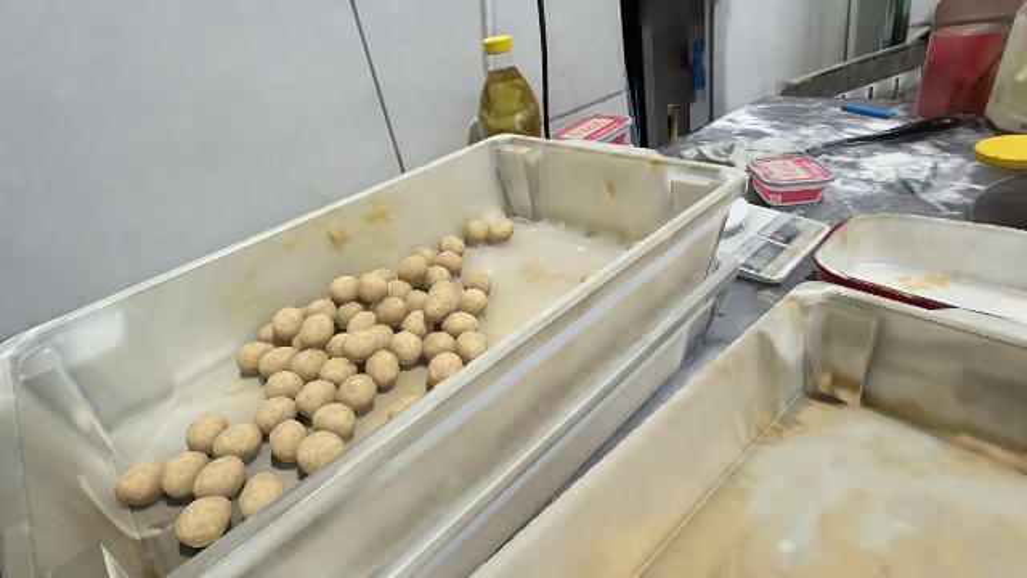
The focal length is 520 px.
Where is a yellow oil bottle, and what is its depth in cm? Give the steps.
Position in the image: (515, 101)
Edge pixels: (480, 95), (534, 94)
Size in the image = √((534 - 480)² + (95 - 94)²) = 54 px
Real size ≈ 6.8 cm
Depth = focal length · real size / size in the image = 520 · 6.8 / 54 = 65.5 cm
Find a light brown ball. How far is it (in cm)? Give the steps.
Position in the image: (137, 490)
Edge pixels: (139, 462), (139, 503)
Size in the image = 503 - 462 = 41 px
Real size ≈ 2.5 cm
Depth = focal length · real size / size in the image = 520 · 2.5 / 41 = 31.7 cm
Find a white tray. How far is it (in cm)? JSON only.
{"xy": [488, 516], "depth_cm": 33.2}
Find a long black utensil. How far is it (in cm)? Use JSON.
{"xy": [957, 121], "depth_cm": 85.3}
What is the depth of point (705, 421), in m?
0.35
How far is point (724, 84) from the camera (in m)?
1.16
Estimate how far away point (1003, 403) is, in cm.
34.3
